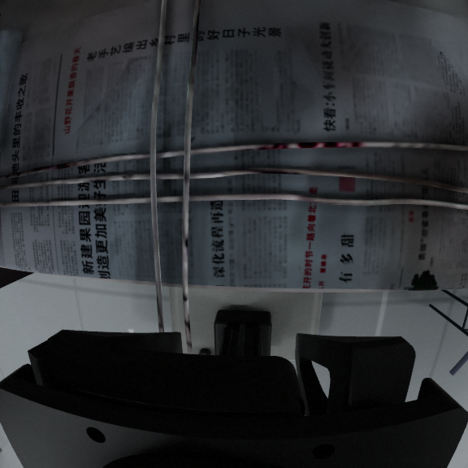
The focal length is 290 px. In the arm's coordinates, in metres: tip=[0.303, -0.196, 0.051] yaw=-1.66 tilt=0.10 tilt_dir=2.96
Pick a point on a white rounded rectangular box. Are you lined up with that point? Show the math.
White rounded rectangular box: at (4, 42)
Where the gripper would land: (246, 280)
Gap right in the picture: about -0.268 m
Gap up in the picture: about 0.256 m
Picture right, in the arm's axes = (cos(yaw), sin(yaw)) = (cos(-1.66), sin(-1.66)) = (-0.089, -0.996)
Picture up, in the arm's axes = (-sin(yaw), cos(yaw)) = (0.996, -0.089)
Move = gap right * picture right + gap up * picture up = -0.268 * (-0.089, -0.996) + 0.256 * (0.996, -0.089) = (0.279, 0.244) m
New position = tip + move = (0.303, -0.196) + (0.279, 0.244) = (0.582, 0.048) m
Length of the move = sqrt(0.279^2 + 0.244^2) = 0.371 m
Lined up (within 0.02 m)? 0.371 >= 0.02, so no
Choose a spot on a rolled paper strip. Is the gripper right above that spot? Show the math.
Rolled paper strip: at (282, 197)
Where the gripper would land: (246, 280)
Gap right in the picture: about 0.029 m
Gap up in the picture: about 0.071 m
Picture right, in the arm's axes = (cos(yaw), sin(yaw)) = (cos(-1.66), sin(-1.66)) = (-0.089, -0.996)
Picture up, in the arm's axes = (-sin(yaw), cos(yaw)) = (0.996, -0.089)
Move = gap right * picture right + gap up * picture up = 0.029 * (-0.089, -0.996) + 0.071 * (0.996, -0.089) = (0.068, -0.035) m
New position = tip + move = (0.303, -0.196) + (0.068, -0.035) = (0.371, -0.231) m
Length of the move = sqrt(0.068^2 + (-0.035)^2) = 0.076 m
Lined up (within 0.02 m)? 0.076 >= 0.02, so no
